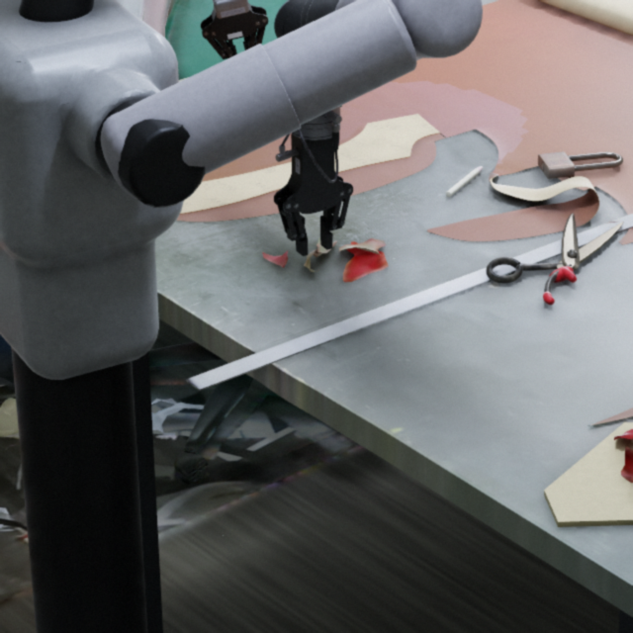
spatial distance the long white ruler at (329, 335) to the grey metal padlock at (553, 165): 0.50 m.
camera-to-long white ruler at (329, 335) distance: 2.51 m.
the surface at (258, 270) depth: 2.65 m.
the surface at (443, 186) depth from viewpoint: 2.85 m.
more distant of the leather offcut at (353, 271) / the surface at (313, 81): The leather offcut at (353, 271).
depth to the grey metal padlock at (553, 165): 2.86 m.
viewer distance to the surface at (227, 38): 3.04 m.
